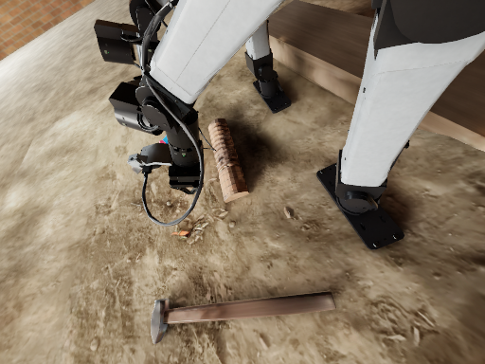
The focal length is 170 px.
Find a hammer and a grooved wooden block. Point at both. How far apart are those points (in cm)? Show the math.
Hammer: at (194, 313), depth ≈ 36.4 cm
Grooved wooden block: at (231, 182), depth ≈ 47.4 cm
Offset across the image ≈ 28.6 cm
Depth offset = 47.4 - 36.4 = 11.0 cm
Total distance = √(offset across the image² + depth offset²) = √(28.6² + 11.0²) = 30.6 cm
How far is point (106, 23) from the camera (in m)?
0.36
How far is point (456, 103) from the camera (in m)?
0.34
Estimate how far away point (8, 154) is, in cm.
113.2
